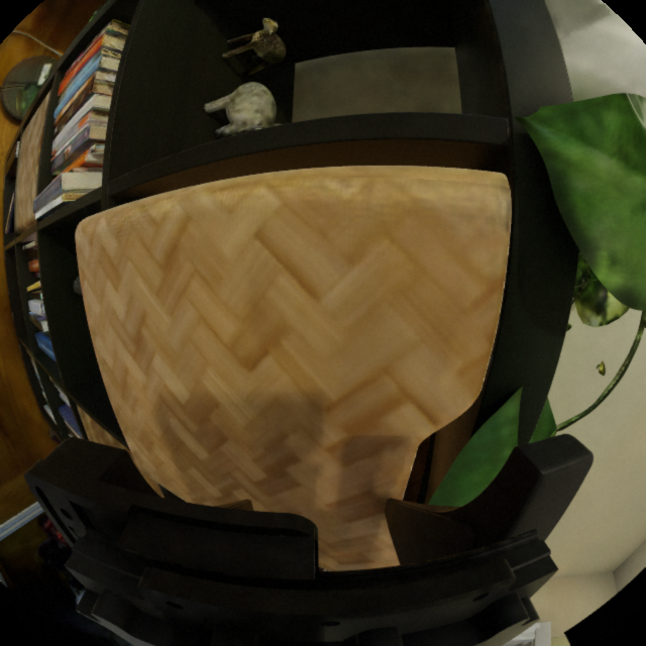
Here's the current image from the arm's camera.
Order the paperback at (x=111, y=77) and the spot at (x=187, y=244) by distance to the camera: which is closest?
The spot at (x=187, y=244)
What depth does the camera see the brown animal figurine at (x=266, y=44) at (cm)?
27.6 centimeters
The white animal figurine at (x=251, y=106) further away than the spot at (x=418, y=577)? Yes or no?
Yes
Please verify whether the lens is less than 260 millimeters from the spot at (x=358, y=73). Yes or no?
No
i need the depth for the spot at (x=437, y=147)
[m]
0.127 meters
